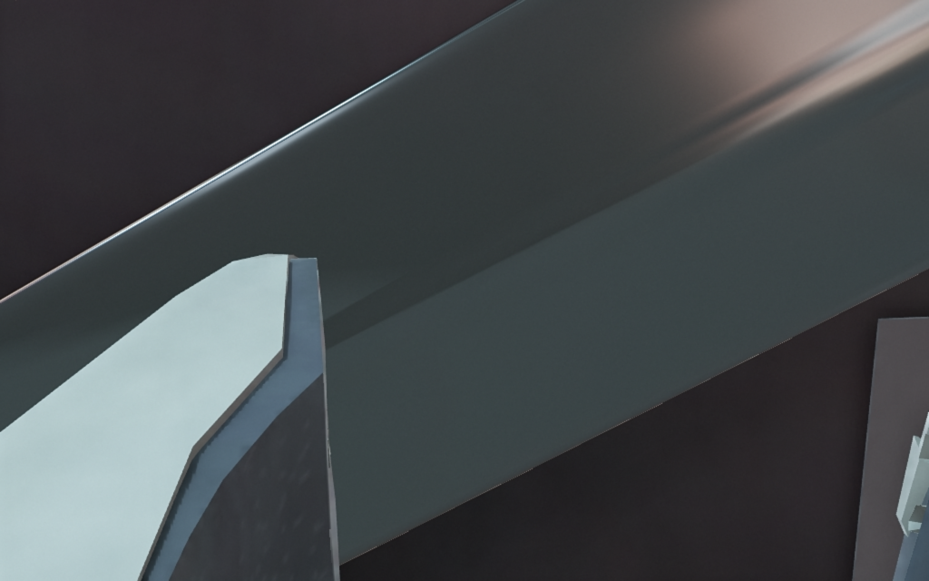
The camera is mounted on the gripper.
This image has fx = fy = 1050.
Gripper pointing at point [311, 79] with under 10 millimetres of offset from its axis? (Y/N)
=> N.
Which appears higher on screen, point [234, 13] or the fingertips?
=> Point [234, 13].
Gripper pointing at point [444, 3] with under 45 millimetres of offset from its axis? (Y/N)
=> Y.
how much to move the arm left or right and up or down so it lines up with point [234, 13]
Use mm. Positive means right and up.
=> [-28, 15]
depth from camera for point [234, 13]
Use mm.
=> 90
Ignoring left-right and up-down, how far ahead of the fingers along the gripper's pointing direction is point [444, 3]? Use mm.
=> 30
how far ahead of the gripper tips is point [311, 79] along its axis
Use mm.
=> 29
